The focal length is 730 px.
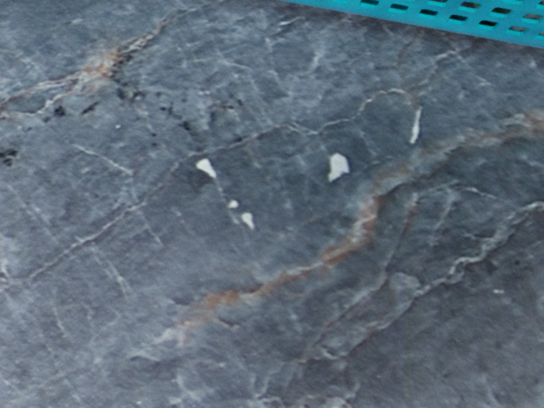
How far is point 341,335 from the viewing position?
25.0 centimetres

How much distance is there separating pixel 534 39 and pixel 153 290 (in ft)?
0.535

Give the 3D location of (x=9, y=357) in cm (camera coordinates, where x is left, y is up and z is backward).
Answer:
(8.7, -5.1, -23.8)

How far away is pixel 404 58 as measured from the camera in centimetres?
28.4

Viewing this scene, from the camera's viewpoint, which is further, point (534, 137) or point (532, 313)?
point (534, 137)

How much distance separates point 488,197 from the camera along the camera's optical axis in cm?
26.9

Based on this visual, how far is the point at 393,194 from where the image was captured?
0.267 metres

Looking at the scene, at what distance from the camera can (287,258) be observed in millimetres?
256

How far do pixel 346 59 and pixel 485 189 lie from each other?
0.230 ft

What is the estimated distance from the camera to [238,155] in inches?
10.51

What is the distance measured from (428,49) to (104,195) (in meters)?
0.134

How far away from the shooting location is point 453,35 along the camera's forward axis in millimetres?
289

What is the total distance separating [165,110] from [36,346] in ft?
0.315

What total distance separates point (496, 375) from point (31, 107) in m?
0.189

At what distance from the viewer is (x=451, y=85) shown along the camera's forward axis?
0.282 meters

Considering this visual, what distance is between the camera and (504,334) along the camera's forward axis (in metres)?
0.254

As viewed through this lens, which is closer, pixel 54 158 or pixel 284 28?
pixel 54 158

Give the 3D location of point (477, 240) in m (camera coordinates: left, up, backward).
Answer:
(-0.072, -0.013, -0.264)

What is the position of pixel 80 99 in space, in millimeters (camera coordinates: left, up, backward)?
(71, 39, -269)

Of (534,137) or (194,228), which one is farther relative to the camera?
(534,137)

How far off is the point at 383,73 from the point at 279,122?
1.75 inches
